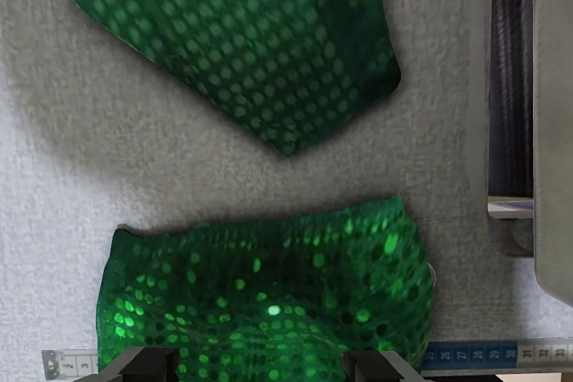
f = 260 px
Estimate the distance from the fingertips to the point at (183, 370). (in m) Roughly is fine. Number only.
0.10
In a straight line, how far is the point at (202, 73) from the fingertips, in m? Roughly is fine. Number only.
0.14
